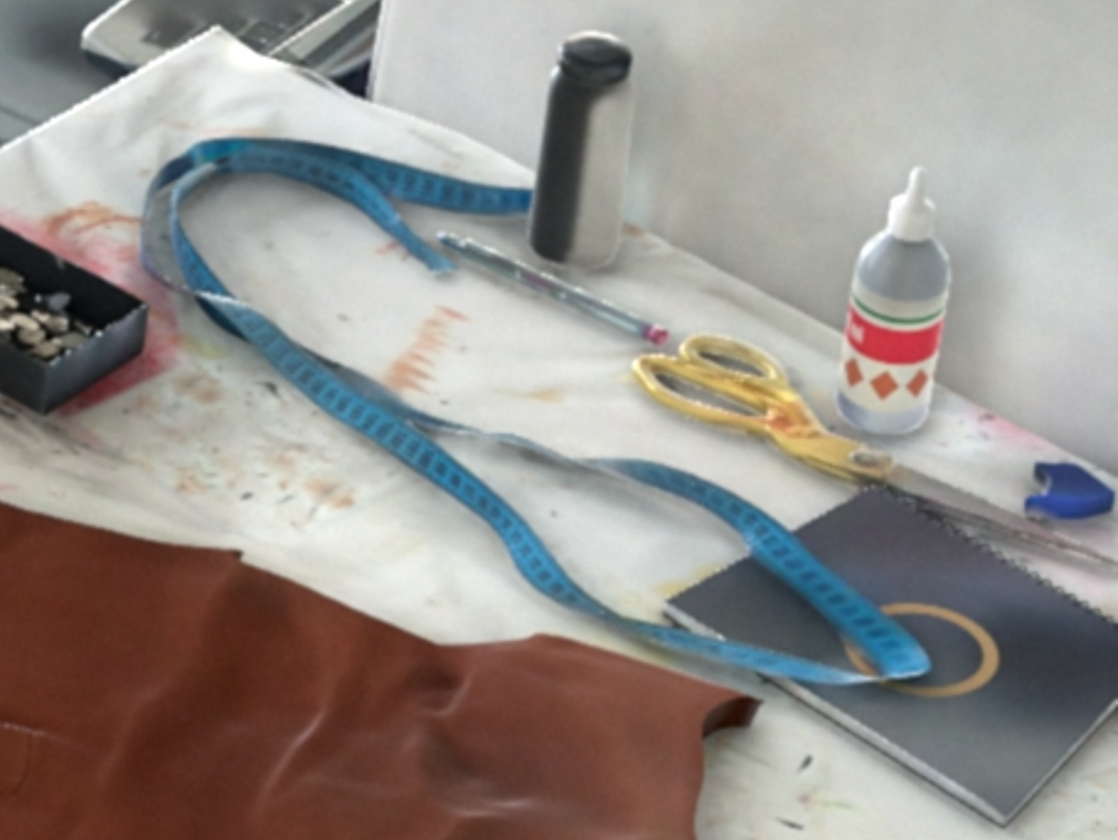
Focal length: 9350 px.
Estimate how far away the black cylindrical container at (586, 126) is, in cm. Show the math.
Physical span: about 12.3 cm
Edge pixels: (569, 268), (598, 34)
Span in the image = sqrt((598 - 569)^2 + (268 - 34)^2) = 236 px
Depth = focal length * physical span / span in the image = 9350 * 12.3 / 236 = 487.3 cm
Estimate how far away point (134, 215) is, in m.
4.785
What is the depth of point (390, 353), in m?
4.699
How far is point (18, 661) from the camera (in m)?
4.448
